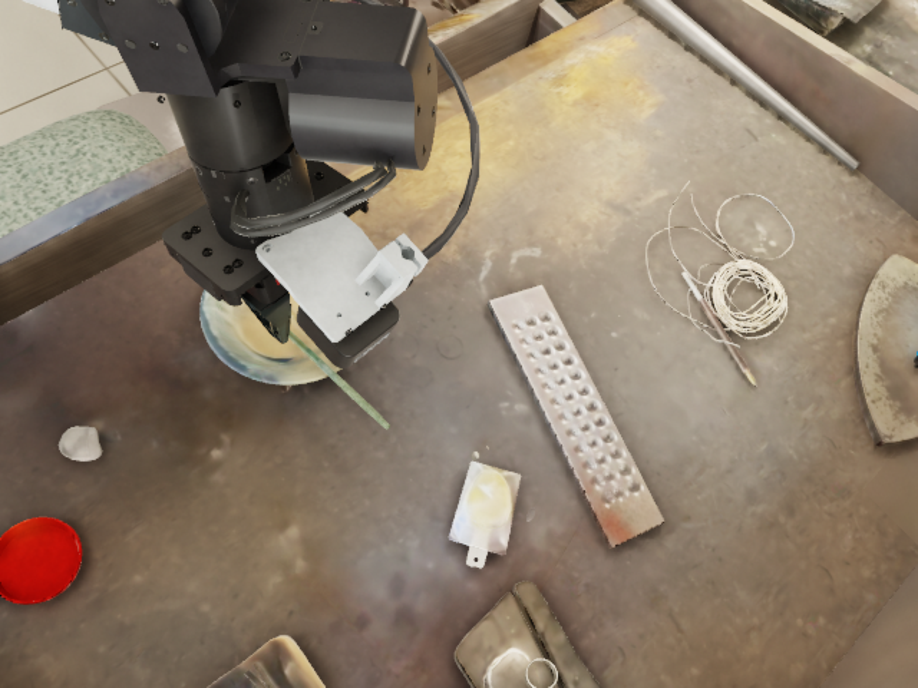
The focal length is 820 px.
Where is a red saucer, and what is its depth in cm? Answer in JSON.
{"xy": [38, 555], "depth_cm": 49.7}
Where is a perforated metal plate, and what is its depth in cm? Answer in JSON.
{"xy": [577, 419], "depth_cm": 59.5}
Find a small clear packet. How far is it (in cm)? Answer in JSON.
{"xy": [498, 495], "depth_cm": 55.3}
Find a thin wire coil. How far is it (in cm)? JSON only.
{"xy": [762, 270], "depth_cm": 68.9}
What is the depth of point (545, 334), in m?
0.624
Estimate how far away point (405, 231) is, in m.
0.656
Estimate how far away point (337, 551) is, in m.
0.531
